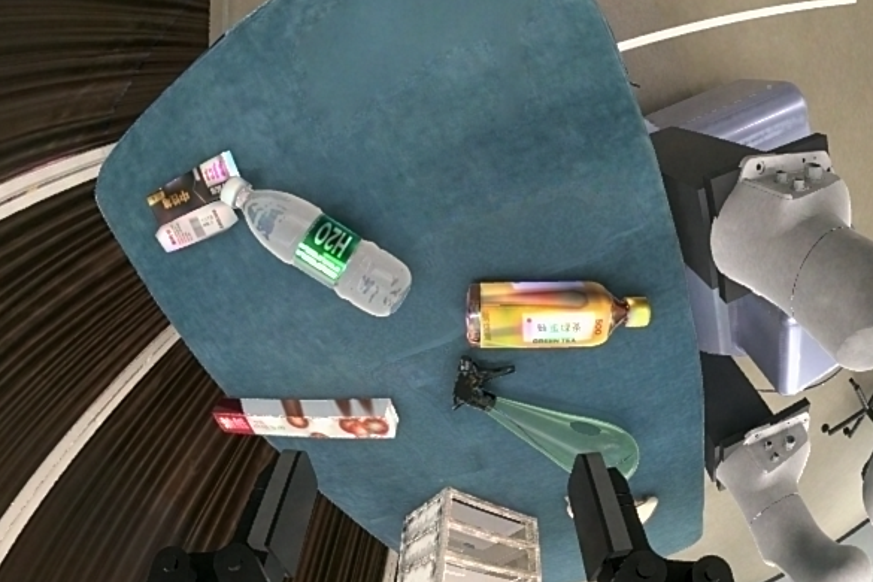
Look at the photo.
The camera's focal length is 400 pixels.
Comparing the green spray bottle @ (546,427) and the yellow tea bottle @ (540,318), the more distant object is the green spray bottle.
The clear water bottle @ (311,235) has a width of 0.062 metres.
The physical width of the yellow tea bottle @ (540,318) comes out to 0.069 metres.
